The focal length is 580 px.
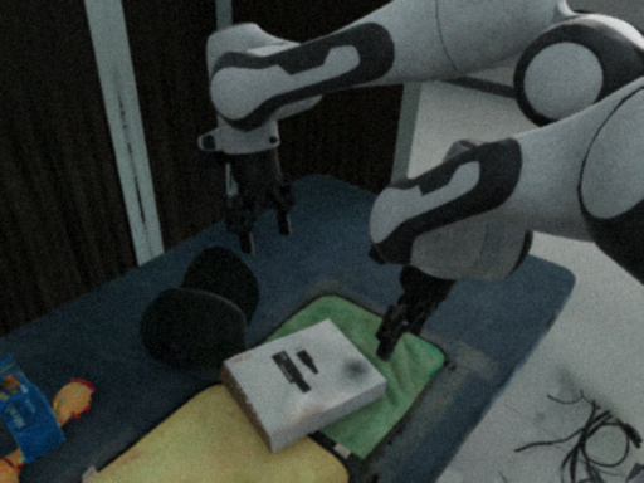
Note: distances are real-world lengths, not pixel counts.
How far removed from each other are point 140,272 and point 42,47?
0.453 meters

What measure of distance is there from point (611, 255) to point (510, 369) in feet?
2.447

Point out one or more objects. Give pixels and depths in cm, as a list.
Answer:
- white box (313, 395): 86.6 cm
- black cap (172, 317): 92.6 cm
- orange rubber chicken (67, 408): 84.4 cm

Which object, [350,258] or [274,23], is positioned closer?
[350,258]

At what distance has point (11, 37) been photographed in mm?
1014

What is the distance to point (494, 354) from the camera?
100.0 centimetres

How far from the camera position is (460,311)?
1092 millimetres

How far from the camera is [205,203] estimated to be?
1.628 metres

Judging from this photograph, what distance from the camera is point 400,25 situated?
629 millimetres

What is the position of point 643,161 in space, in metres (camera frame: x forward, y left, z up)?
(0.250, -0.139, 0.034)

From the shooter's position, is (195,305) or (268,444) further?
(195,305)

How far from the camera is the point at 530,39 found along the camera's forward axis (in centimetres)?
59.2

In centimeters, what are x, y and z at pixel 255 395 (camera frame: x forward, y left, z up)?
(86.2, 9.8, -22.9)

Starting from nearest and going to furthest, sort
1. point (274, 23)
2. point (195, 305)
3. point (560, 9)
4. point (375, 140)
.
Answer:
point (560, 9)
point (195, 305)
point (274, 23)
point (375, 140)

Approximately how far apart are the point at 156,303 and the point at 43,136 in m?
0.424

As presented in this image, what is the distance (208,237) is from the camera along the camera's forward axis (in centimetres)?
128.4

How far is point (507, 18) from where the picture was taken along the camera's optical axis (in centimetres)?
58.0

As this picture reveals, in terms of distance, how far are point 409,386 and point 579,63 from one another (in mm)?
586
